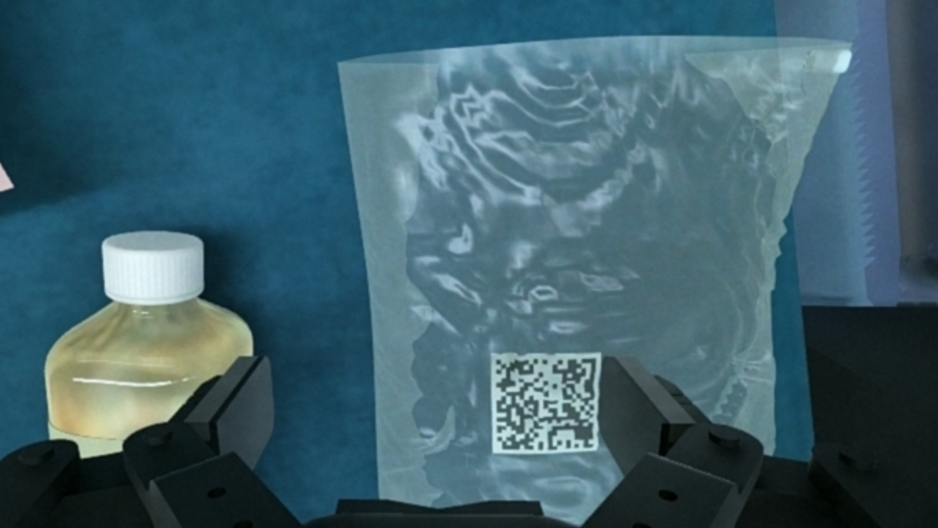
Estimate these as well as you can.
Q1. In 3D, how far are the fingertips from the spot at pixel (530, 360) in cm?
A1. 5.1

Q2. how far sideways is the spot at pixel (935, 132) from the tool tip
Use cm. Count right as positive.
A2. +30.2

